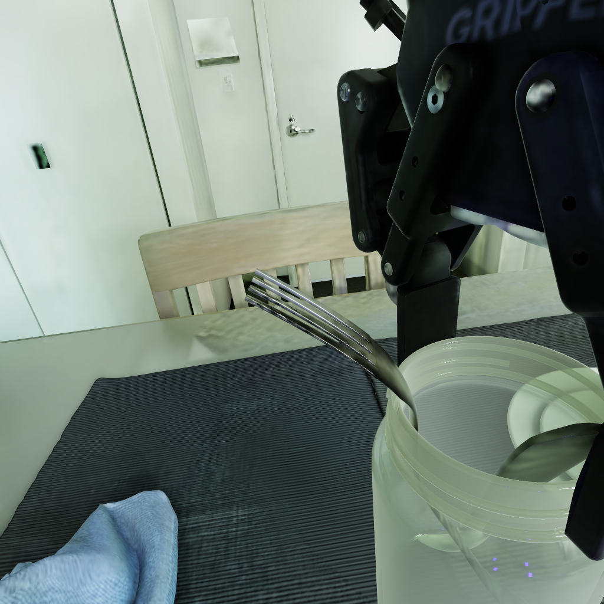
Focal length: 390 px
Estimate how far the point at (90, 358) lies from the fork at (374, 364) in the physical scene.
=> The distance is about 546 millimetres.
Estimate the true distance between the point at (69, 87) and the point at (187, 595).
=> ~1788 millimetres
What's the as-the-crow-flies distance from the point at (258, 412) to the point at (551, 316)?
=> Looks like 403 millimetres.
I need to know which is nearer the camera, the point at (551, 316) or the fork at (374, 364).
=> The fork at (374, 364) sits closer.
How far from the camera would you say the point at (69, 87) is?
=> That's 1482 millimetres.
distance camera the point at (258, 412)
=> Roughly 407 millimetres from the viewpoint.
I'm trying to tell which is farther from the camera, the point at (370, 460) or the point at (90, 358).
=> The farther one is the point at (90, 358).
